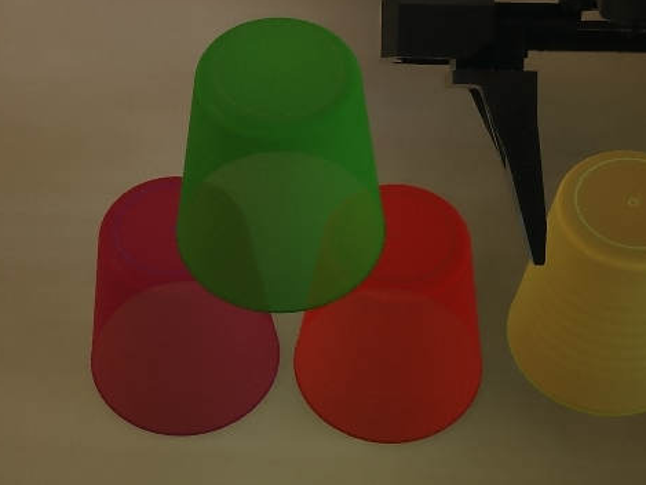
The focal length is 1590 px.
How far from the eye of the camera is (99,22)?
76.3 cm

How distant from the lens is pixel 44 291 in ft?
2.18

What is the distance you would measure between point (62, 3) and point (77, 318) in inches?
7.44

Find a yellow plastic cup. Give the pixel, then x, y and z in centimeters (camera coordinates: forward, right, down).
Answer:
(620,221), at (55.9, 10.5, -0.8)

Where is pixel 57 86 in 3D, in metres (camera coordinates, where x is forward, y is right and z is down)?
(0.737, -0.123, -0.073)

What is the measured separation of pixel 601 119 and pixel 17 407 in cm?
29.4

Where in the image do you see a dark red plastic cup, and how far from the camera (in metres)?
[189,360], 0.591 metres

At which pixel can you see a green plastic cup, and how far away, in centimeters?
(244, 177), 51.4 centimeters

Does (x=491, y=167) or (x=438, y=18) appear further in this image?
(x=491, y=167)

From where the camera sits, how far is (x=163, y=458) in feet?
2.02

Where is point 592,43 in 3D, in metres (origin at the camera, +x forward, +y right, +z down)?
(0.569, 0.097, -0.072)

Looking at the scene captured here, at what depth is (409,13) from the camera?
0.54 meters

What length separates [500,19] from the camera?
549mm

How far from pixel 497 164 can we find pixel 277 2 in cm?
14.5

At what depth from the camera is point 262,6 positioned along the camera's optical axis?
771 millimetres

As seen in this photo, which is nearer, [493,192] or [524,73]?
[524,73]

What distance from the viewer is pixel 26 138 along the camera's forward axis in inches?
28.21

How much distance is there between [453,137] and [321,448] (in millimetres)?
174

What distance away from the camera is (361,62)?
0.75 m

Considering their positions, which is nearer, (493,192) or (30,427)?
(30,427)
